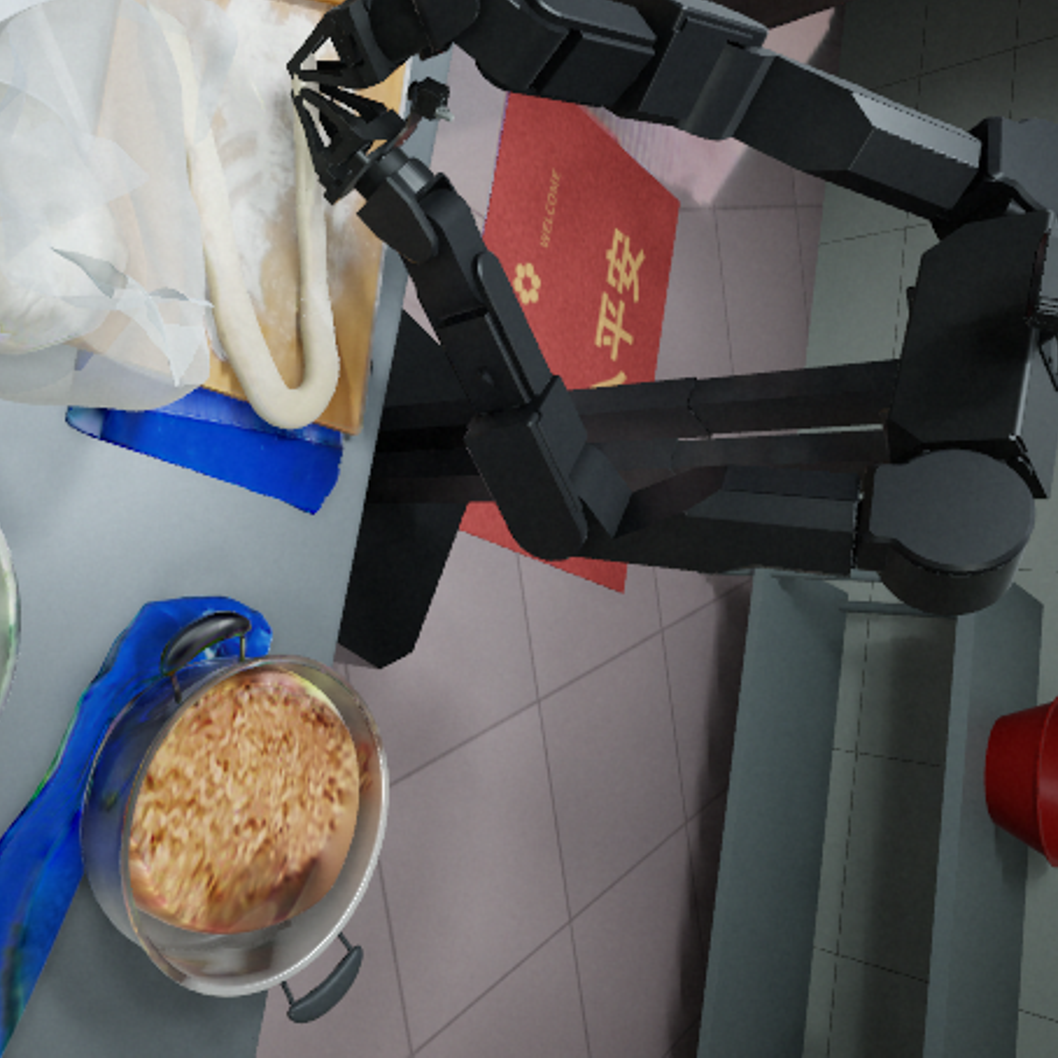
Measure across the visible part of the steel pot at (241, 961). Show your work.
Real size ≈ 28.6 cm
Opposite edges: (189, 990), (292, 655)
Size in the image = sqrt((292 - 189)^2 + (990 - 655)^2) = 350 px
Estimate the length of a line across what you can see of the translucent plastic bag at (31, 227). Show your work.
Real size ≈ 27.8 cm
Opposite edges: (17, 402), (51, 0)
Size in the image = sqrt((51 - 17)^2 + (402 - 0)^2) = 403 px
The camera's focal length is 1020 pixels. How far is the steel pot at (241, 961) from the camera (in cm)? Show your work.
Distance from the camera = focal length * real size / size in the image = 1020 * 28.6 / 350 = 83.3 cm
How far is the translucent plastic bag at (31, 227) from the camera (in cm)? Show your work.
Distance from the camera = focal length * real size / size in the image = 1020 * 27.8 / 403 = 70.4 cm
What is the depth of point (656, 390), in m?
1.363
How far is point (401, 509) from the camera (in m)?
1.878
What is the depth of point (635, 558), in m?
1.041
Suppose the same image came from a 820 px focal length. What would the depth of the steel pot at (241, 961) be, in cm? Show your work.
Distance from the camera = focal length * real size / size in the image = 820 * 28.6 / 350 = 67.0 cm
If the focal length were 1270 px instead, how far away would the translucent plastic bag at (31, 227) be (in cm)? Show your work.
Distance from the camera = focal length * real size / size in the image = 1270 * 27.8 / 403 = 87.6 cm
